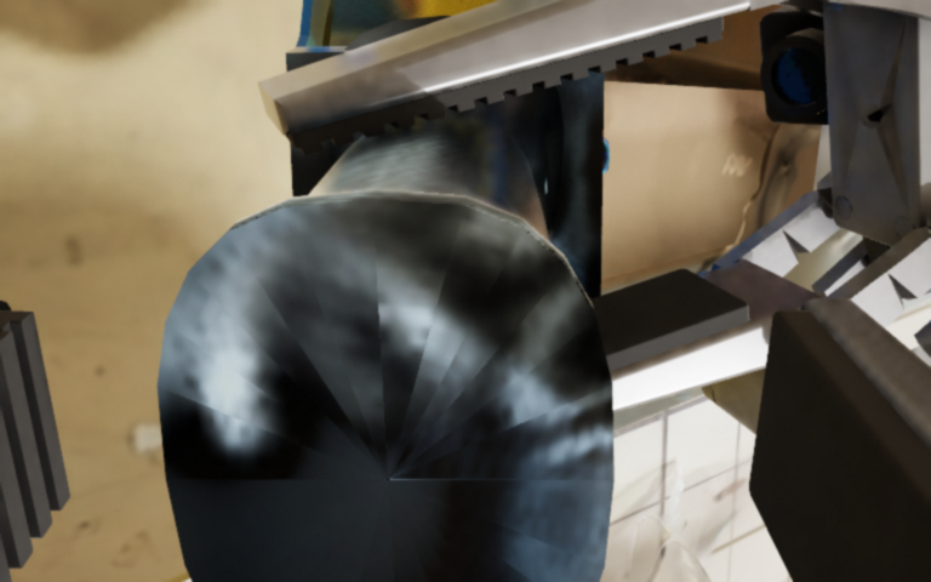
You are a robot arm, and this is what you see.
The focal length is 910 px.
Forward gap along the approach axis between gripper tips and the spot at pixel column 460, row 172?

Approximately 1.2cm.

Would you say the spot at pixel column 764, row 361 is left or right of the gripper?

My answer: right.

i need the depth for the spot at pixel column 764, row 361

14.8cm from the camera.

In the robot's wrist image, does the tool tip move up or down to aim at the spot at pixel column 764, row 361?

Down, in its own frame.

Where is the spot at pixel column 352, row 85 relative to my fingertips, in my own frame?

To get to the spot at pixel column 352, row 85: 0.9cm left, 2.4cm up and 2.9cm forward.

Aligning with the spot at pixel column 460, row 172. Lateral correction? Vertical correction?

0.5cm right and 1.7cm up, roughly.

